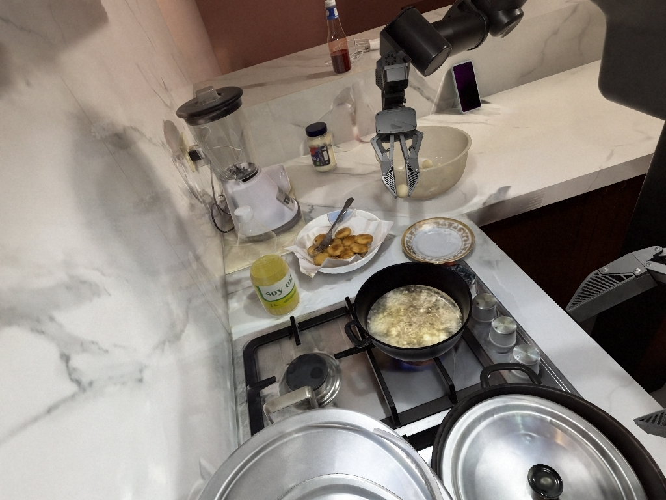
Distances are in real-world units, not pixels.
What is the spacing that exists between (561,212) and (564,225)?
6.4 centimetres

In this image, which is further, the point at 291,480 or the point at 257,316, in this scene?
the point at 257,316

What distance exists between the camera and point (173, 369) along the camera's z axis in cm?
48.3

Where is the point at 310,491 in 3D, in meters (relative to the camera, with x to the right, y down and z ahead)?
(-0.020, 0.213, 0.342)

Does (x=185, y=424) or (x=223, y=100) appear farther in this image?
(x=223, y=100)

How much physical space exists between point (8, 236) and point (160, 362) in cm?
22.3

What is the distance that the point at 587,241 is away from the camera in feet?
4.303

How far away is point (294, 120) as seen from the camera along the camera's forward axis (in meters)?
1.269

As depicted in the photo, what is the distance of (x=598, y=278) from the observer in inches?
14.51

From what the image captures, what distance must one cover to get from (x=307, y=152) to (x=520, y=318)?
2.986 feet

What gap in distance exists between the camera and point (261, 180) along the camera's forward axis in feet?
3.157

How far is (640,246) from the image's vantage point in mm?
882

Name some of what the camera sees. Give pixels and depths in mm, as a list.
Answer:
- burner cap (309, 371): 652 mm
- black frying pan (412, 312): 649 mm
- large aluminium pot (436, 493): 354 mm
- stove component (252, 403): 653 mm
- mayonnaise jar (322, 142): 1156 mm
- yellow cooking oil bottle (287, 298): 768 mm

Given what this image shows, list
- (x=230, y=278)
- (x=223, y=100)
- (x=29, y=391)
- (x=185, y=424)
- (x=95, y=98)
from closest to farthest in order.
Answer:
(x=29, y=391) < (x=185, y=424) < (x=95, y=98) < (x=223, y=100) < (x=230, y=278)

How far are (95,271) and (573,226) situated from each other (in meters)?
1.343

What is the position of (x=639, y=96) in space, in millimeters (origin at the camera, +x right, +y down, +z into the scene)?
(463, -233, 585)

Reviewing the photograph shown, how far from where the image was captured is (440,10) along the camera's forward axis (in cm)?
160.8

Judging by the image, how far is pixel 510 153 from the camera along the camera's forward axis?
3.545 feet
